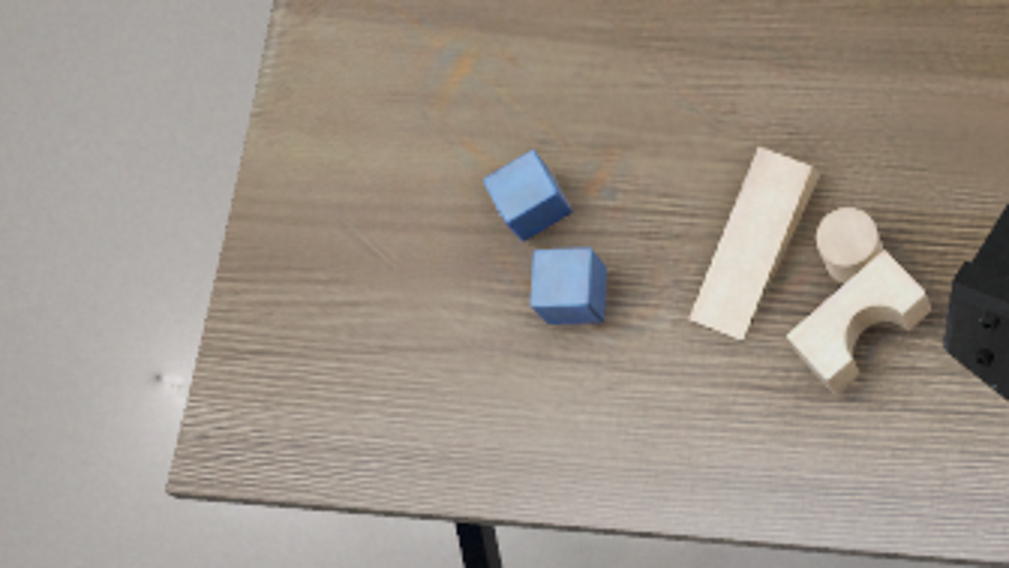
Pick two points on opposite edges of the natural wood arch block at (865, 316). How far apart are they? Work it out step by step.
Physical size ~ 6.2 cm
Opposite edges: (809, 366), (912, 276)
Size in pixels = sqrt((912 - 809)**2 + (366 - 276)**2) = 137 px
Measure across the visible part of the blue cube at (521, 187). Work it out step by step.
Physical size ~ 3.8 cm
Opposite edges: (507, 163), (546, 228)
Size in pixels = sqrt((546 - 507)**2 + (228 - 163)**2) = 76 px
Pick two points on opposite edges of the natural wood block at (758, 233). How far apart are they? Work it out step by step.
Physical size ~ 9.0 cm
Opposite edges: (717, 333), (789, 159)
Size in pixels = sqrt((789 - 717)**2 + (333 - 159)**2) = 188 px
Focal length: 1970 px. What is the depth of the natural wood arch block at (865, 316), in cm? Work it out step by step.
Depth = focal length * physical size / size in pixels = 1970 * 6.2 / 137 = 89.2 cm
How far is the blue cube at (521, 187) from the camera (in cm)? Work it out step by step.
Depth = focal length * physical size / size in pixels = 1970 * 3.8 / 76 = 98.5 cm
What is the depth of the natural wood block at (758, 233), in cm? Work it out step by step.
Depth = focal length * physical size / size in pixels = 1970 * 9.0 / 188 = 94.3 cm
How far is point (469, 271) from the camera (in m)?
0.977
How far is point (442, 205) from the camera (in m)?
0.993
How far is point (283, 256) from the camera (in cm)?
99.8
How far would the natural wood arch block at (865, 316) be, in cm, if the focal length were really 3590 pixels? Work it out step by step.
Depth = focal length * physical size / size in pixels = 3590 * 6.2 / 137 = 162.5 cm
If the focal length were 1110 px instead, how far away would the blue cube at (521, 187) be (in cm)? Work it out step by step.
Depth = focal length * physical size / size in pixels = 1110 * 3.8 / 76 = 55.5 cm
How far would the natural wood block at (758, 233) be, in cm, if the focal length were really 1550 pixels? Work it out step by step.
Depth = focal length * physical size / size in pixels = 1550 * 9.0 / 188 = 74.2 cm
